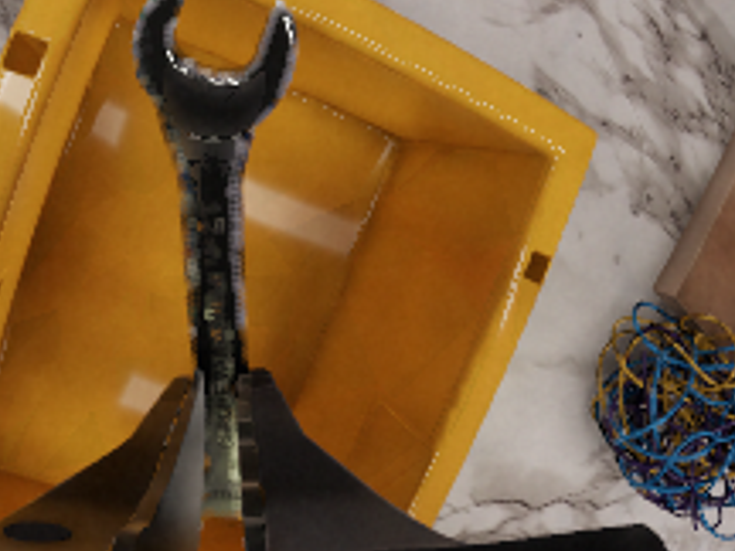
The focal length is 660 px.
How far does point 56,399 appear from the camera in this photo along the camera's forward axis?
7.24 inches

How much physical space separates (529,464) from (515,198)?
0.503 feet

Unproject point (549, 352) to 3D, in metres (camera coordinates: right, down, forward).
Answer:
(0.072, 0.029, 0.253)

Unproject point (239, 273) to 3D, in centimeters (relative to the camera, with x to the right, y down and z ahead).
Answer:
(-2.3, 0.0, 12.0)

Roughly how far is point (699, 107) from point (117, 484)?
0.27 meters

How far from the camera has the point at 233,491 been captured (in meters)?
0.16

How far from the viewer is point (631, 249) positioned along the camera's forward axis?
25.8 cm

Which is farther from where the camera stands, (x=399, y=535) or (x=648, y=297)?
(x=648, y=297)

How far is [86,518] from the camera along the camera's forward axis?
2.77 inches

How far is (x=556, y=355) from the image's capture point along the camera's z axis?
10.02 inches

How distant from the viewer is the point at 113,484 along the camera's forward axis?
0.08 metres

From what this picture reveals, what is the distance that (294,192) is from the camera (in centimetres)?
19.9

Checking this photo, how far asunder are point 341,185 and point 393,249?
29 mm

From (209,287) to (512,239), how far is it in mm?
66

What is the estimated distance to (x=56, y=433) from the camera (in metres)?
0.19
